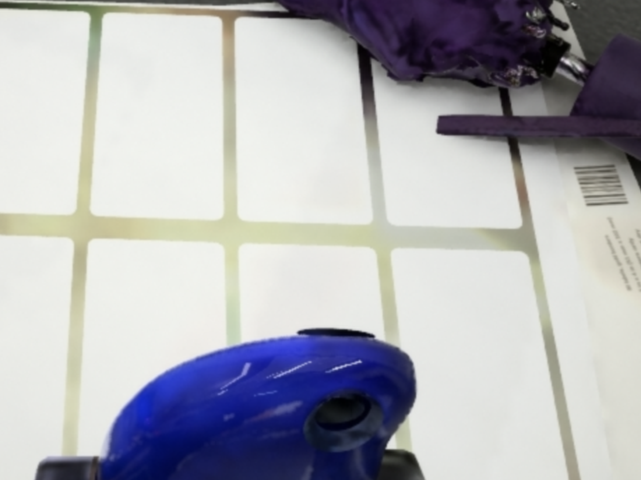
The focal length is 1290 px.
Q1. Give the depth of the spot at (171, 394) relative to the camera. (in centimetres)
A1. I'd estimate 12.2 centimetres.

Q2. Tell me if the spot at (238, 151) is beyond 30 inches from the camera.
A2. No

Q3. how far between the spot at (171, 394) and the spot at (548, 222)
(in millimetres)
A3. Around 348 millimetres, point to point.

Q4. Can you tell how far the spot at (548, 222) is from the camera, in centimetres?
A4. 45.8 centimetres, roughly.

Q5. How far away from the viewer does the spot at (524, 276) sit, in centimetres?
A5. Estimated at 44.3 centimetres.

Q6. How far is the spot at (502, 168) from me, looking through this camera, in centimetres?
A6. Around 46.9 centimetres.

